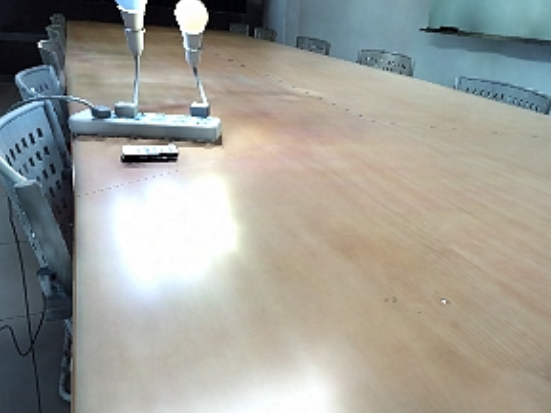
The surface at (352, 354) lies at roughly 371 mm from the camera.
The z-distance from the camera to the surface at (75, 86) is 1461 mm.
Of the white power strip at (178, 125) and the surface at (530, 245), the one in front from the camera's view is the surface at (530, 245).
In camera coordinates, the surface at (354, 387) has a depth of 337 mm.
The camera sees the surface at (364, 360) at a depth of 364 mm.
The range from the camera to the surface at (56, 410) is 1311 mm.
